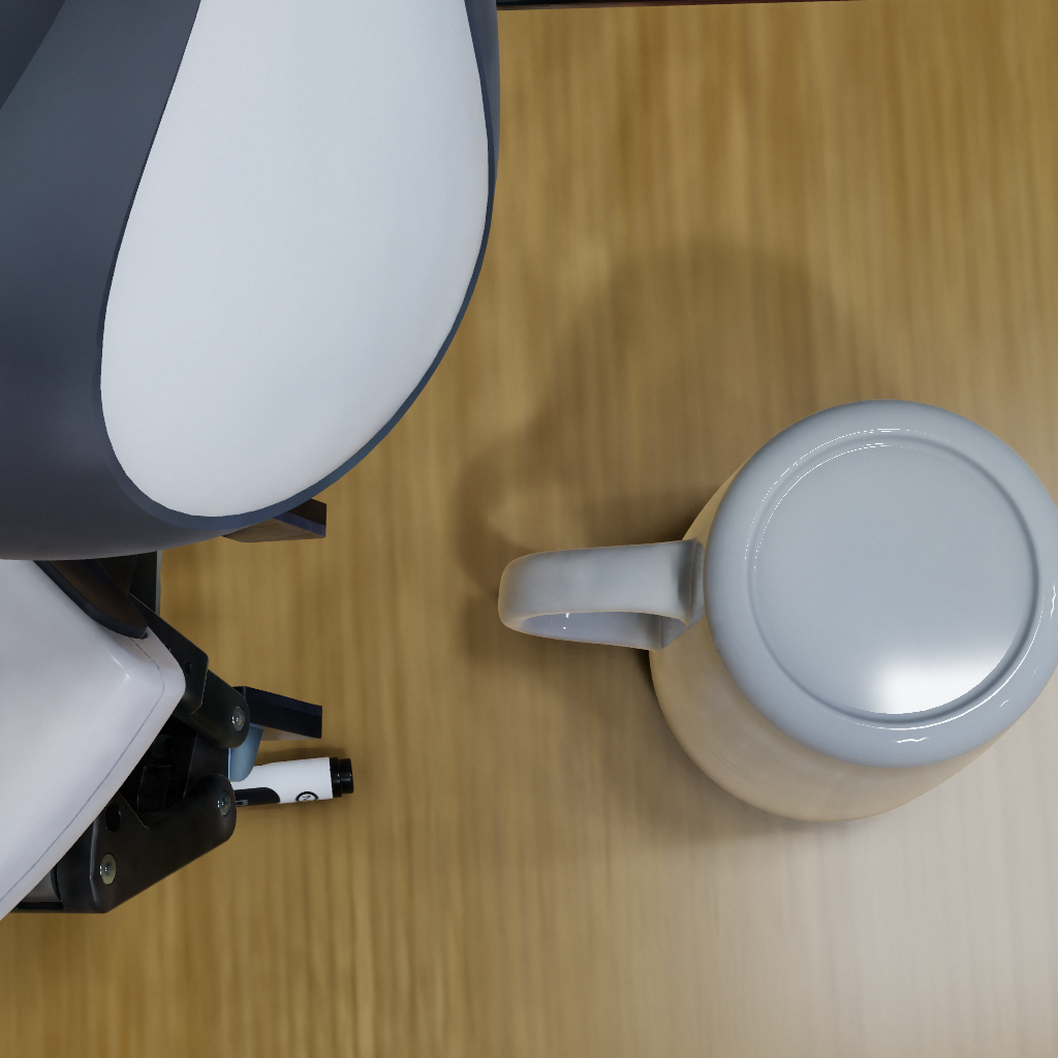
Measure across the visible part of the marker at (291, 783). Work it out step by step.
Real size ≈ 1.0 cm
Edge pixels: (289, 760), (293, 801)
Size in the image = √((293 - 289)² + (801 - 760)²) = 41 px
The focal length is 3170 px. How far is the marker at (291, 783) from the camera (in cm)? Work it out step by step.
Distance = focal length × real size / size in the image = 3170 × 1.0 / 41 = 77.3 cm
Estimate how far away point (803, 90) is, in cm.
83.3
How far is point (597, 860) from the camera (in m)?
0.796
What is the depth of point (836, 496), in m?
0.693
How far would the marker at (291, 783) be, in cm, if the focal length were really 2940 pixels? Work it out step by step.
Distance = focal length × real size / size in the image = 2940 × 1.0 / 41 = 71.7 cm
